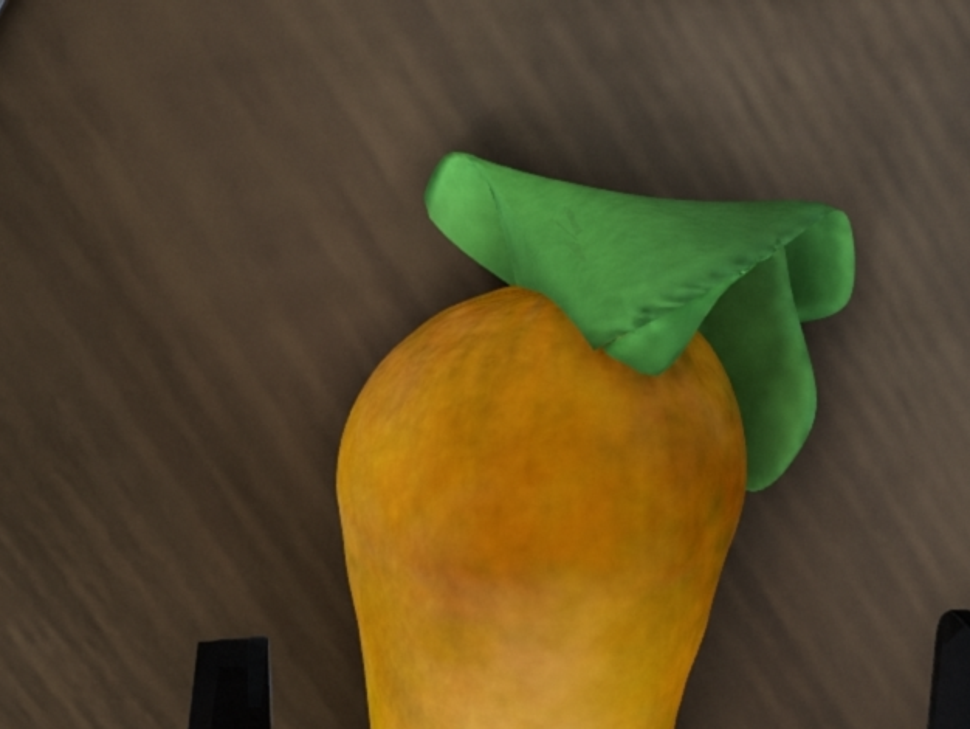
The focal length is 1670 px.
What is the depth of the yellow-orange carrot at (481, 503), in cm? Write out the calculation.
Real size ≈ 4.1 cm
Edge pixels: (339, 455), (717, 583)
Size in the image = √((717 - 339)² + (583 - 455)²) = 399 px
Distance from the camera = focal length · real size / size in the image = 1670 · 4.1 / 399 = 17.2 cm
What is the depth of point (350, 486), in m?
0.17
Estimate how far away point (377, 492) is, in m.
0.17
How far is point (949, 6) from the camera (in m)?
0.19
